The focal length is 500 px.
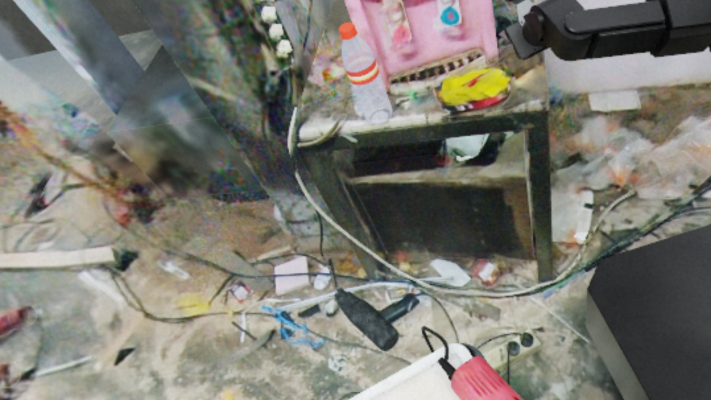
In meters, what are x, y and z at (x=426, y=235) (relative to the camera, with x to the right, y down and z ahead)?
(0.222, 0.110, 1.564)

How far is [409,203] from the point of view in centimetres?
144.8

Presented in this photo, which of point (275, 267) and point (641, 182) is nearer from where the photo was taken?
point (641, 182)

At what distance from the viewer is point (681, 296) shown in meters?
1.108

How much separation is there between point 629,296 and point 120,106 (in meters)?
1.955

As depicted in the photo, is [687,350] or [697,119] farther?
[697,119]

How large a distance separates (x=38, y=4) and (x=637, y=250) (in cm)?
204.1

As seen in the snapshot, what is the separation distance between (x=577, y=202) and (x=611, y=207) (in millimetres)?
102

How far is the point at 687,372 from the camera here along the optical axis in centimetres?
101.5

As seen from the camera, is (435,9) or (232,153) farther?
(232,153)

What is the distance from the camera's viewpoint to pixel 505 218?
1400 millimetres

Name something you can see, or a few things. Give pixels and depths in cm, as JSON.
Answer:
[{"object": "dark weathered furniture", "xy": [435, 205], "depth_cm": 142.4}, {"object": "empty plastic bottle", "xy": [363, 60], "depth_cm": 93.8}, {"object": "pale wooden slat", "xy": [82, 255], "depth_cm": 216.3}]

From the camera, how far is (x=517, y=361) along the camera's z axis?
1353 mm

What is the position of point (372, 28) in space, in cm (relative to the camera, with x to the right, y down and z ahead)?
(3.5, -34.2, 100.0)

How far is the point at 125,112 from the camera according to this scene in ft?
6.644

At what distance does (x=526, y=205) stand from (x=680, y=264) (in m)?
0.370

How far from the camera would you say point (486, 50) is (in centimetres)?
103.3

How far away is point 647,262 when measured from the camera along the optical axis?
117.9 centimetres
